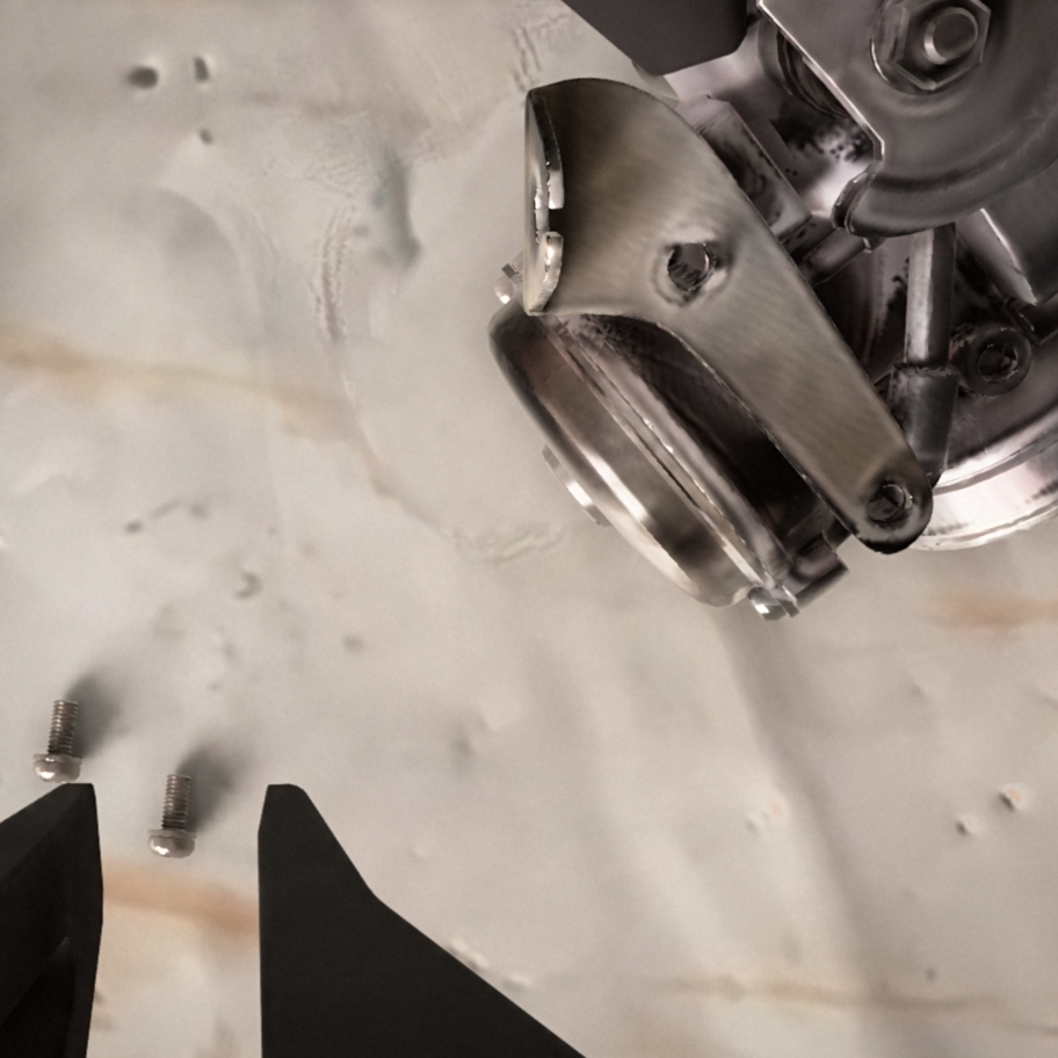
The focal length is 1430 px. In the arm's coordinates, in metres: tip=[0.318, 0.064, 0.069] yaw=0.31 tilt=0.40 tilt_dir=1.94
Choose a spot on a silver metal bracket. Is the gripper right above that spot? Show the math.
Silver metal bracket: pixel (611, 150)
Where the gripper would land: (276, 678)
Error right in the image ≈ 0.045 m
Error up in the image ≈ 0.073 m
Image right, in the arm's axes = (cos(yaw), sin(yaw)) = (cos(0.31), sin(0.31)) = (0.952, 0.305)
Image up, in the arm's axes = (-sin(yaw), cos(yaw)) = (-0.305, 0.952)
Move = error right · image right + error up · image up = 0.045 · (0.952, 0.305) + 0.073 · (-0.305, 0.952) = (0.021, 0.083) m
New position = tip + move = (0.318, 0.064) + (0.021, 0.083) = (0.339, 0.147) m
Distance to move = √(0.021² + 0.083²) = 0.086 m
Lined up (within 0.02 m)? 0.086 ≥ 0.02, so no
